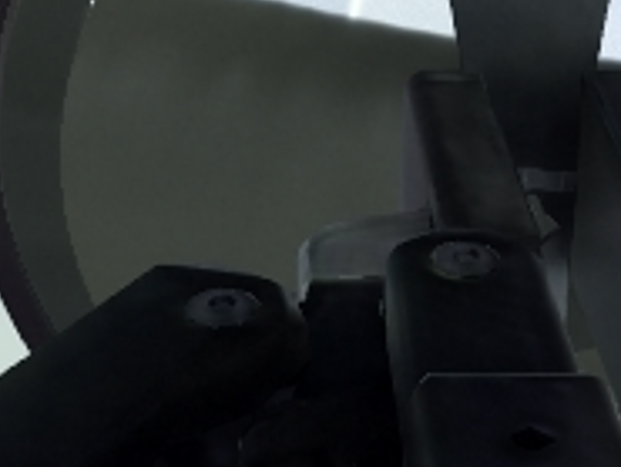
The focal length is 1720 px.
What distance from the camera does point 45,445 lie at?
0.105 meters

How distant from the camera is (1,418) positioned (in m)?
0.107

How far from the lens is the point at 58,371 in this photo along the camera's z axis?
0.112 meters

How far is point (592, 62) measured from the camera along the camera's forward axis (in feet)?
0.544

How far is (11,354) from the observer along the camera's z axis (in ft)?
1.118

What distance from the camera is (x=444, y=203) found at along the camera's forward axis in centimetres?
14.2
